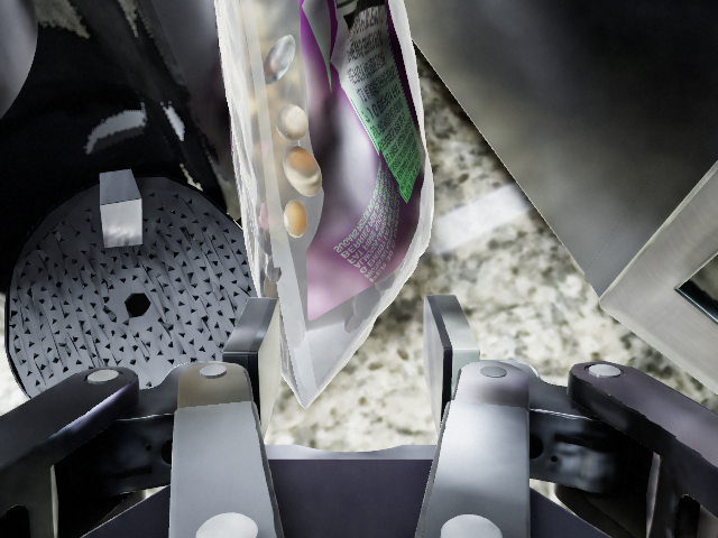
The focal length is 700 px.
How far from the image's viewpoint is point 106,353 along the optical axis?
0.30m

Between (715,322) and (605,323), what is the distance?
0.09 metres

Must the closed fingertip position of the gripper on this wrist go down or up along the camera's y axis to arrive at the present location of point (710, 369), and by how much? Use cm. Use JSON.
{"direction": "down", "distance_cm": 2.3}

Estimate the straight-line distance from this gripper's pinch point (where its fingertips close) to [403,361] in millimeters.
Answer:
154

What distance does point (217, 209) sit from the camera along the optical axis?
319 mm

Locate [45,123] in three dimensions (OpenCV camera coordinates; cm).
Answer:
(-12.7, -5.9, 28.1)

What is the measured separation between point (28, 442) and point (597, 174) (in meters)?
0.21

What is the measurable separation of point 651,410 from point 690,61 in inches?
4.57

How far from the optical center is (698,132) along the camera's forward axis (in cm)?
19.5

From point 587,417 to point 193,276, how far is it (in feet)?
0.73

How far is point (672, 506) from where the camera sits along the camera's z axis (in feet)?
0.34

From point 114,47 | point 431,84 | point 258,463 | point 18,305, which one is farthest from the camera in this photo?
point 431,84

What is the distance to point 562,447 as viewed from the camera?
0.393 feet

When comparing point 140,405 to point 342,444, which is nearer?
point 140,405

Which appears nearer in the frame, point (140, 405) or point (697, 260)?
point (140, 405)

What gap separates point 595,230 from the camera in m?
0.28

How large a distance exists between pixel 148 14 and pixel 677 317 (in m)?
0.21

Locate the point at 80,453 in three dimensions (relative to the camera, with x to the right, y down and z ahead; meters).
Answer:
(-0.047, 0.031, 0.116)

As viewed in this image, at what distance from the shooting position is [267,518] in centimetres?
7.8

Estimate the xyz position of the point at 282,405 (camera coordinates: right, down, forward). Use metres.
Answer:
(-0.035, 0.063, 0.320)

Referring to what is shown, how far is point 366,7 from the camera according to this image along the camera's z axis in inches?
10.10

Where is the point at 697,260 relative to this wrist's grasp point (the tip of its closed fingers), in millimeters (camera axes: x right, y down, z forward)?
(106, -18, 43)

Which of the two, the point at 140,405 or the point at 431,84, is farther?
the point at 431,84

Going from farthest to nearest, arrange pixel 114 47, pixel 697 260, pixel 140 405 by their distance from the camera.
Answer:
1. pixel 114 47
2. pixel 697 260
3. pixel 140 405

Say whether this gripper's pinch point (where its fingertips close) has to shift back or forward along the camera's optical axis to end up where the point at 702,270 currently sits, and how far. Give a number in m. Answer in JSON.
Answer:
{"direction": "forward", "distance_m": 0.052}

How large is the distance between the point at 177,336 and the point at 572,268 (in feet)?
0.61

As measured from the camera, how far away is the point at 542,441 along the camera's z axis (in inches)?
4.74
